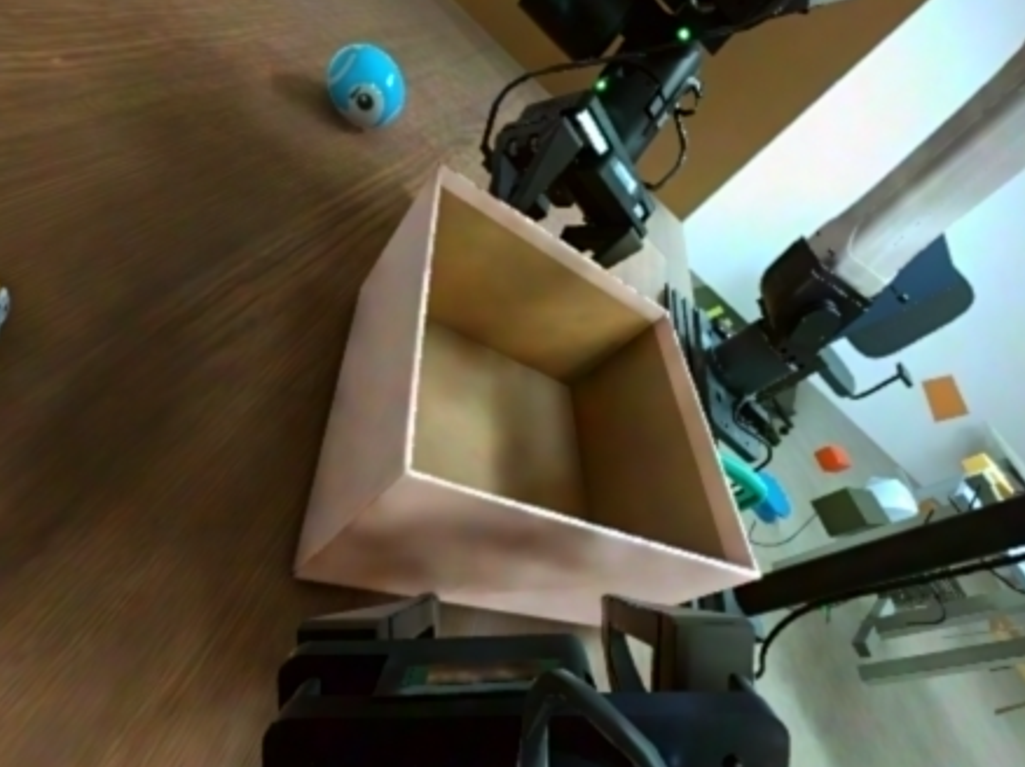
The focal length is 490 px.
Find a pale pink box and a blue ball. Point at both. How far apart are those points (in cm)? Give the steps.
Pale pink box: pixel (532, 356), depth ≈ 36.6 cm
Blue ball: pixel (359, 80), depth ≈ 37.5 cm
Difference in the image plane ≈ 25.1 cm
Depth difference = 37.5 - 36.6 = 0.9 cm
Straight-line distance = sqrt(difference in the image plane^2 + depth difference^2) = sqrt(25.1^2 + 0.9^2) = 25.1 cm
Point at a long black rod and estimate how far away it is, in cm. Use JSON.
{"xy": [967, 571], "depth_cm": 25.7}
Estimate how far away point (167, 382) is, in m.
0.21
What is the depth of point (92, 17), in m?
0.30
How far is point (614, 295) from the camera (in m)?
0.32
